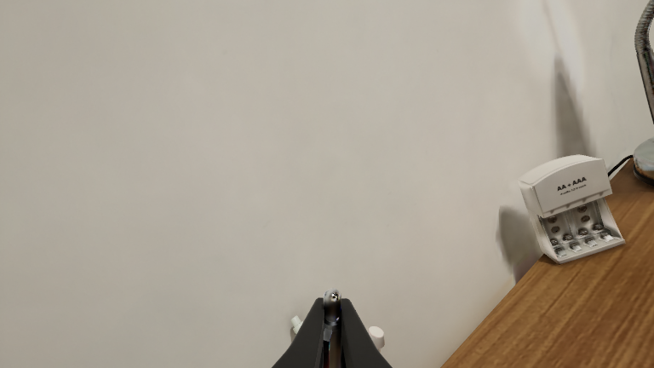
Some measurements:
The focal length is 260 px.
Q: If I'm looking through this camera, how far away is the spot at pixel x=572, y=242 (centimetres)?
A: 29.3 cm
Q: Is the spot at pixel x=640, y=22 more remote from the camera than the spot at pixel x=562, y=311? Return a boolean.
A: True
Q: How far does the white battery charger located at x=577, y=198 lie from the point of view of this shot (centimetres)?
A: 26.6 cm
